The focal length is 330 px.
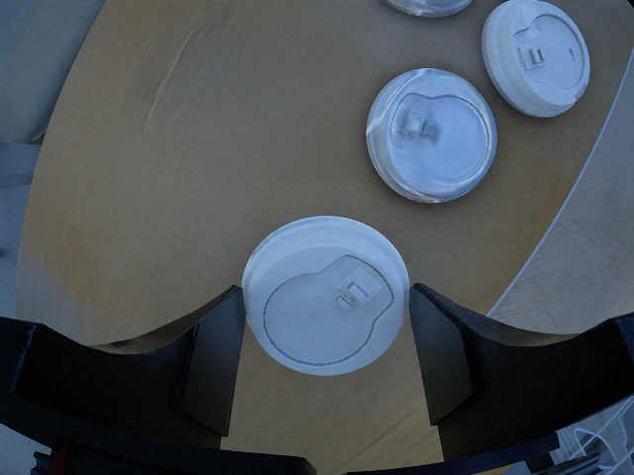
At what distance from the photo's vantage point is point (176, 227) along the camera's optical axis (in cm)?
19.6

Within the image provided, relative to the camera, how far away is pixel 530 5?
0.418 ft

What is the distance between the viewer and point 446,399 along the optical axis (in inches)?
3.75

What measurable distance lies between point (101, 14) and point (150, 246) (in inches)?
6.64

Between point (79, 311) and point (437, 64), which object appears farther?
point (79, 311)

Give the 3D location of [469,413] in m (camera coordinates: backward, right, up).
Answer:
(-0.082, 0.047, -0.054)

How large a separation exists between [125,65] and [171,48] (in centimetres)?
3.5

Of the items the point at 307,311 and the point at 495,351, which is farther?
the point at 307,311

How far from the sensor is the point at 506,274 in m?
0.206

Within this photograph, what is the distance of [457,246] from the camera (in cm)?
19.9

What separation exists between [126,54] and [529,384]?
0.247 m

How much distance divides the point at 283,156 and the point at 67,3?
440 mm

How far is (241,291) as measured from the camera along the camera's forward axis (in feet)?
0.467

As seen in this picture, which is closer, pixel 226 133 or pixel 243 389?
pixel 226 133

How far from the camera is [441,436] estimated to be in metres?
0.104

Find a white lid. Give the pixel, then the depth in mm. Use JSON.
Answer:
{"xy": [293, 295], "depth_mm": 136}

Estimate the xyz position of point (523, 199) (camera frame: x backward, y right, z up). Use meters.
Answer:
(-0.189, 0.140, 0.026)

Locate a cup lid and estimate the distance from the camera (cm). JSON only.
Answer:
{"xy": [528, 38], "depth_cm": 13.7}

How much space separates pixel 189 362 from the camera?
0.279ft
